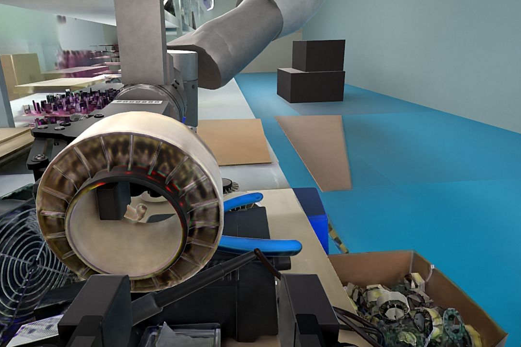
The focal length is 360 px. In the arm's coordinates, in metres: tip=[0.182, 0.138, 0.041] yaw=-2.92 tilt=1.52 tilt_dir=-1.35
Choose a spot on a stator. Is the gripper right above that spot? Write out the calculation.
Stator: pixel (129, 249)
Where the gripper would land: below the image
Error right in the image ≈ -0.035 m
Error up in the image ≈ 0.056 m
Image right, in the arm's axes = (cos(yaw), sin(yaw)) = (cos(-2.92), sin(-2.92)) = (-0.976, -0.220)
Image up, in the arm's axes = (-sin(yaw), cos(yaw)) = (0.220, -0.976)
Move = error right × image right + error up × image up = -0.035 × (-0.976, -0.220) + 0.056 × (0.220, -0.976) = (0.046, -0.047) m
Goal = tip + move = (0.182, 0.138) + (0.046, -0.047) = (0.228, 0.091) m
Length of the move = √(0.046² + (-0.047)²) = 0.066 m
Lined up (within 0.02 m)? 0.066 ≥ 0.02, so no
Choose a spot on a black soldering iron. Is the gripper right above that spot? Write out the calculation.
Black soldering iron: pixel (144, 303)
Where the gripper would land: below the image
Error right in the image ≈ -0.064 m
Error up in the image ≈ 0.159 m
Image right, in the arm's axes = (cos(yaw), sin(yaw)) = (cos(-2.92), sin(-2.92)) = (-0.976, -0.220)
Image up, in the arm's axes = (-sin(yaw), cos(yaw)) = (0.220, -0.976)
Move = error right × image right + error up × image up = -0.064 × (-0.976, -0.220) + 0.159 × (0.220, -0.976) = (0.097, -0.141) m
Goal = tip + move = (0.182, 0.138) + (0.097, -0.141) = (0.279, -0.003) m
Length of the move = √(0.097² + (-0.141)²) = 0.171 m
Lined up (within 0.02 m)? 0.171 ≥ 0.02, so no
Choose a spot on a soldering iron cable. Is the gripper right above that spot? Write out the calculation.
Soldering iron cable: pixel (362, 333)
Where the gripper would land: below the image
Error right in the image ≈ 0.112 m
Error up in the image ≈ 0.170 m
Image right, in the arm's axes = (cos(yaw), sin(yaw)) = (cos(-2.92), sin(-2.92)) = (-0.976, -0.220)
Image up, in the arm's axes = (-sin(yaw), cos(yaw)) = (0.220, -0.976)
Move = error right × image right + error up × image up = 0.112 × (-0.976, -0.220) + 0.170 × (0.220, -0.976) = (-0.072, -0.191) m
Goal = tip + move = (0.182, 0.138) + (-0.072, -0.191) = (0.110, -0.053) m
Length of the move = √((-0.072)² + (-0.191)²) = 0.204 m
Lined up (within 0.02 m)? 0.204 ≥ 0.02, so no
